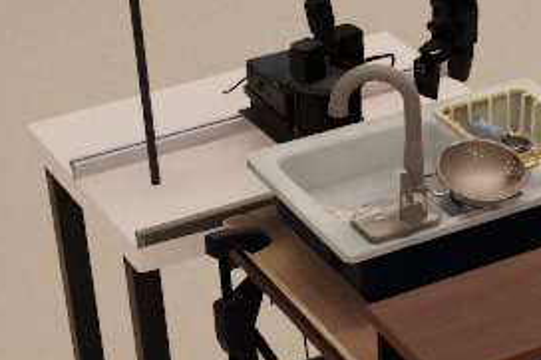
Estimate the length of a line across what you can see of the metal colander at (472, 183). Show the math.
Actual size ≈ 8.7 cm
Opposite edges: (458, 206), (498, 143)
Size in pixels = √((498 − 458)² + (206 − 143)²) = 75 px
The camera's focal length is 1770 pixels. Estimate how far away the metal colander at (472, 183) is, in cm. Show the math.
Depth = focal length × actual size / size in pixels = 1770 × 8.7 / 75 = 205.3 cm
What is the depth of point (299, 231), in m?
1.995
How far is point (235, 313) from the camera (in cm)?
202.1
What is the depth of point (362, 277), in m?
1.884
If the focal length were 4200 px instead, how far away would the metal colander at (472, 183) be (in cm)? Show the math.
Depth = focal length × actual size / size in pixels = 4200 × 8.7 / 75 = 487.2 cm
